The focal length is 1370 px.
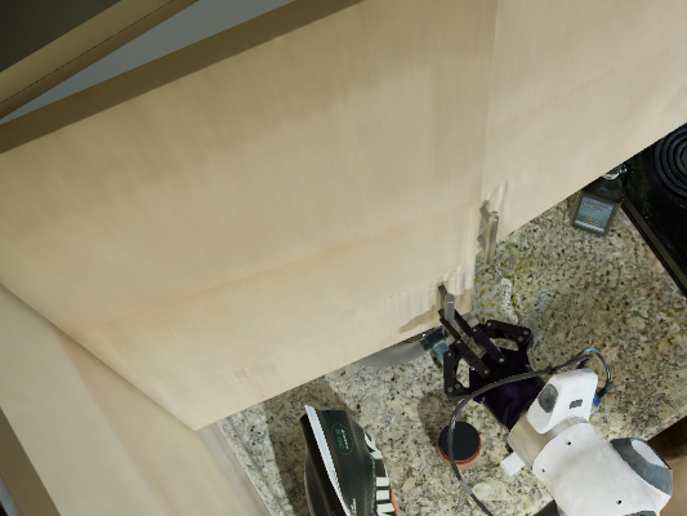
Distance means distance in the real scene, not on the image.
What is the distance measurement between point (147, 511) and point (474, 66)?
423 mm

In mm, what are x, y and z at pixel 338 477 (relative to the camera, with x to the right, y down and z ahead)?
(-8, 337, 2102)

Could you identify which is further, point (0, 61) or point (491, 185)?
point (491, 185)

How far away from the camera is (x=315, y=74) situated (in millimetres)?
911

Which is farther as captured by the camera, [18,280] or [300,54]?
[18,280]

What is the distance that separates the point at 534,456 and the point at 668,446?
1824 millimetres

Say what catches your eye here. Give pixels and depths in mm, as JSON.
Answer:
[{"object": "dark glass bottle", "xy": [609, 187], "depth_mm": 2243}, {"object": "cabinet door", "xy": [328, 208], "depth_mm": 1186}]

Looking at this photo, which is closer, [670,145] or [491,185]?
[491,185]

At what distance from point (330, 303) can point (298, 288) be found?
0.12m

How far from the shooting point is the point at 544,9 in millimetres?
1180

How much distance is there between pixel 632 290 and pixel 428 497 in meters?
0.52

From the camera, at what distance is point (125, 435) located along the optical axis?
1.20 m

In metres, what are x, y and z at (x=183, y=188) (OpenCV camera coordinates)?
(-0.117, -0.051, 1.006)

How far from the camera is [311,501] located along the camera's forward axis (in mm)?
2211

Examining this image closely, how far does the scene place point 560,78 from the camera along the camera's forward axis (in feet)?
4.53

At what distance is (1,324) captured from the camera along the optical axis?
0.94 meters

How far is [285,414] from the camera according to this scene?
242.3cm

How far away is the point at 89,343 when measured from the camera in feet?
4.16
